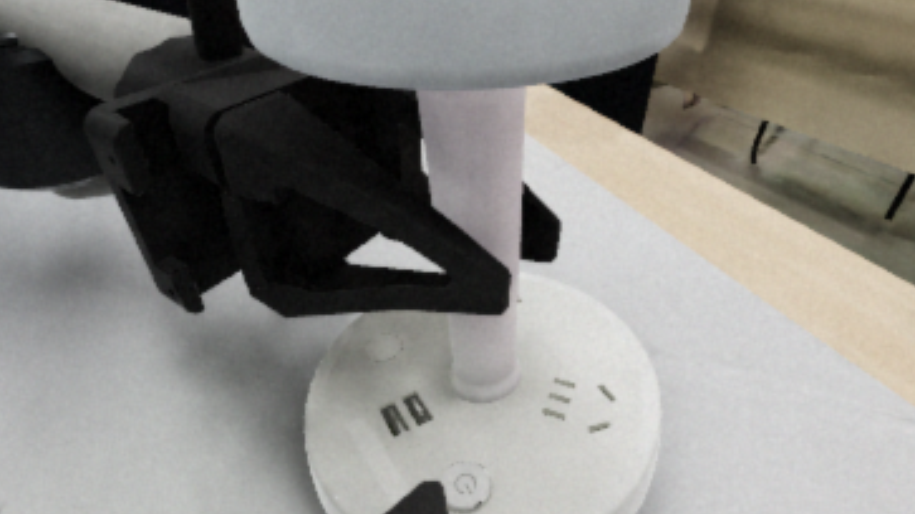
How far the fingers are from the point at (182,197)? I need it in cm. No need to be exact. 11 centimetres
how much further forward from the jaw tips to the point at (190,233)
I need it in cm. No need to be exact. 6 centimetres
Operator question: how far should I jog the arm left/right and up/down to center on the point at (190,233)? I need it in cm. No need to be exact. left: 8 centimetres / up: 5 centimetres
